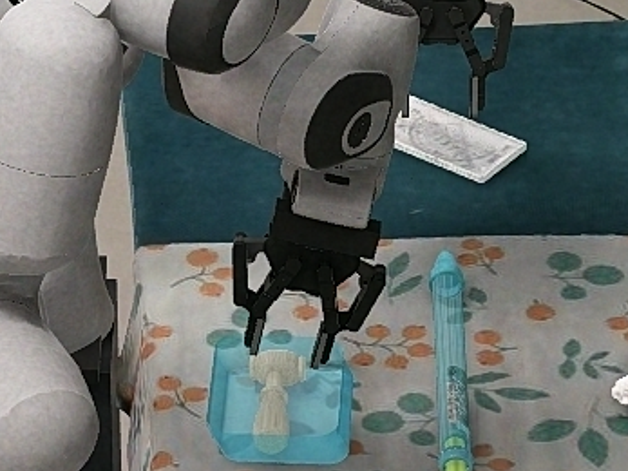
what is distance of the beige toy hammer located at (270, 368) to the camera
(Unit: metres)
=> 3.48
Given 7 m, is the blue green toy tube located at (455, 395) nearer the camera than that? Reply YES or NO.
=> YES
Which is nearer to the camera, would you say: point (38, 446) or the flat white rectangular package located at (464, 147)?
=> point (38, 446)
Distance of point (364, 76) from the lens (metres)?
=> 3.23
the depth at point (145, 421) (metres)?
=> 3.50
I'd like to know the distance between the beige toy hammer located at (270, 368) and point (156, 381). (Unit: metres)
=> 0.11
